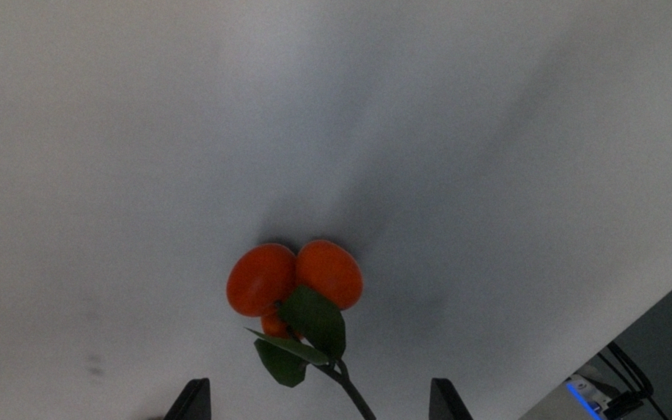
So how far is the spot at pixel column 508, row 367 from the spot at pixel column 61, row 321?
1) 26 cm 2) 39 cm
2) 39 cm
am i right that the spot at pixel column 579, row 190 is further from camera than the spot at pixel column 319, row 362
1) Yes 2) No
1) Yes
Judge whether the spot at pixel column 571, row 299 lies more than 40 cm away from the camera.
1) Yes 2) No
2) No
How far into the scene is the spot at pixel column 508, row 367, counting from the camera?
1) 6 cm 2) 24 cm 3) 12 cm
2) 24 cm
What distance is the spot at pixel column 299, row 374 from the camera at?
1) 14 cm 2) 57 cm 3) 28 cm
1) 14 cm
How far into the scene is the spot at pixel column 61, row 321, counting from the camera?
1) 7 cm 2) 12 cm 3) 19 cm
3) 19 cm
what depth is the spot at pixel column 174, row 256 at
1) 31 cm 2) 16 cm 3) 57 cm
2) 16 cm
